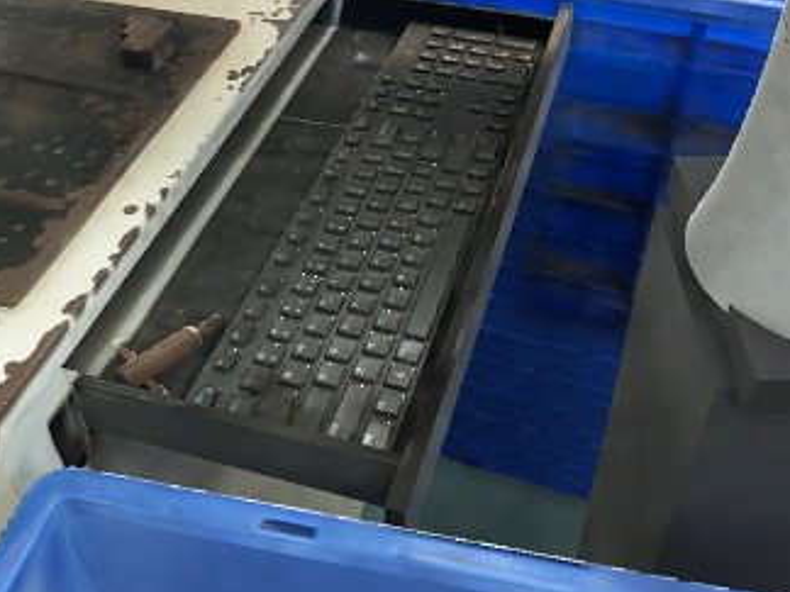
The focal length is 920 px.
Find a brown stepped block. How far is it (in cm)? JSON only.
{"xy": [152, 49], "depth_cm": 64.9}
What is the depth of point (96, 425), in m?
0.529
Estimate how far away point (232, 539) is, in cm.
42.1
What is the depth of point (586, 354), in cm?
112.1
